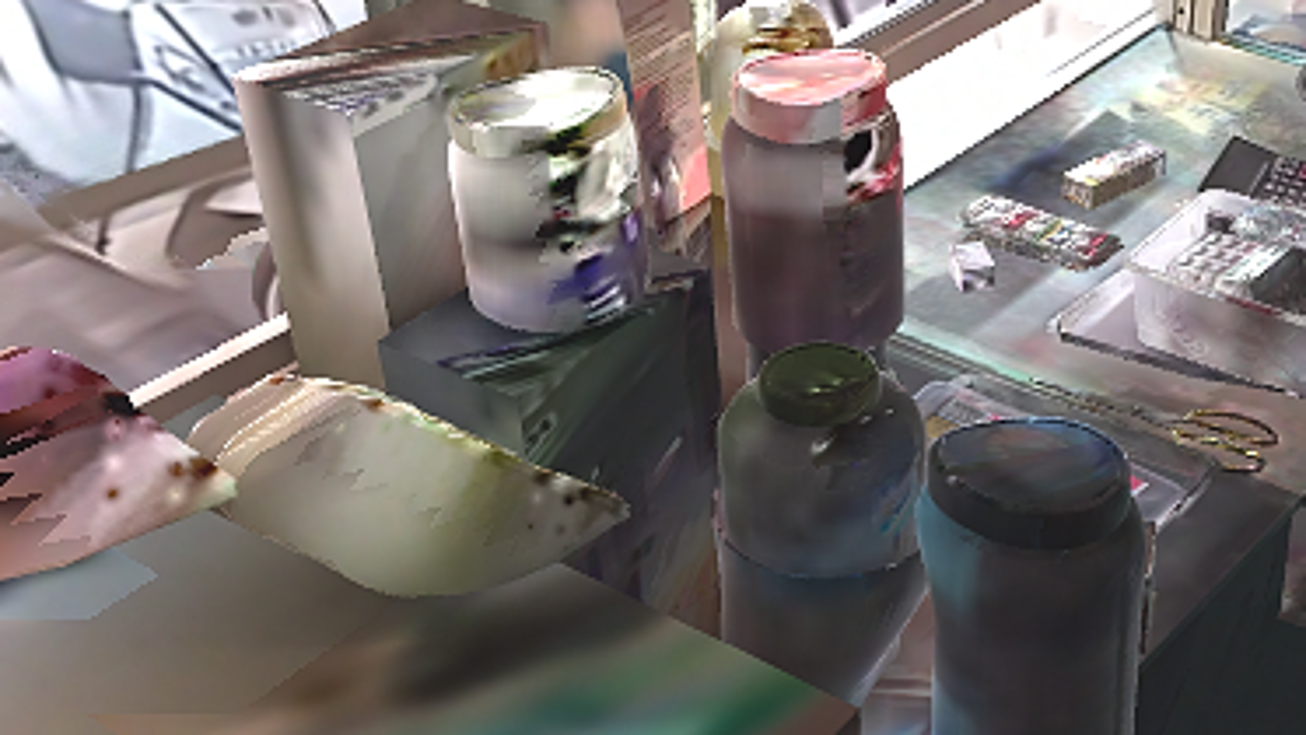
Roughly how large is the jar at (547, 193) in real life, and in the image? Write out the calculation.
Real size ≈ 14.9 cm
Opposite edges: (531, 73), (567, 328)
Size in pixels = sqrt((567 - 531)^2 + (328 - 73)^2) = 258 px
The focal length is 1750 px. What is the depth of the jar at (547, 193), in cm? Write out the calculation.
Depth = focal length * real size / size in pixels = 1750 * 14.9 / 258 = 101.1 cm
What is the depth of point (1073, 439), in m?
1.00
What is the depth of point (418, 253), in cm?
102.4
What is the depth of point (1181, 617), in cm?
119.7
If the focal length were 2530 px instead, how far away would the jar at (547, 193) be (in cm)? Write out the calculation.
Depth = focal length * real size / size in pixels = 2530 * 14.9 / 258 = 146.1 cm
